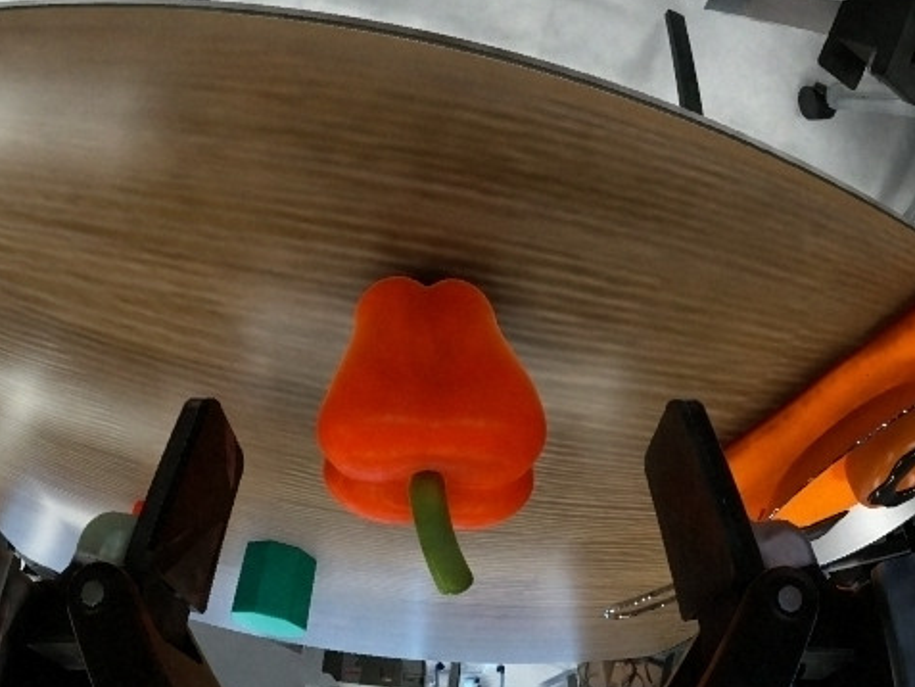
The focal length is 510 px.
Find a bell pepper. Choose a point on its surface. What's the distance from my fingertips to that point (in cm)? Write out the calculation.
Where the fingertips would meet: at (443, 385), depth ≈ 10.5 cm
Bell pepper: at (457, 453), depth ≈ 8.7 cm
Ahead = object depth - fingertip depth = 8.7 - 10.5 = -1.8 cm
Right of the fingertips ≈ 0.3 cm
Down from the fingertips ≈ 0.9 cm
Total distance = sqrt(ahead^2 + right^2 + down^2) = sqrt((-1.8)^2 + 0.3^2 + 0.9^2) = 2.0 cm
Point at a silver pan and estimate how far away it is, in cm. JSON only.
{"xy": [856, 536], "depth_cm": 18.5}
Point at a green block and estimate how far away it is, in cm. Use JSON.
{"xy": [265, 570], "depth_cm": 20.9}
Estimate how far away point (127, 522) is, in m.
0.068
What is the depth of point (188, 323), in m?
0.141
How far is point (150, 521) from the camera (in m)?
0.066
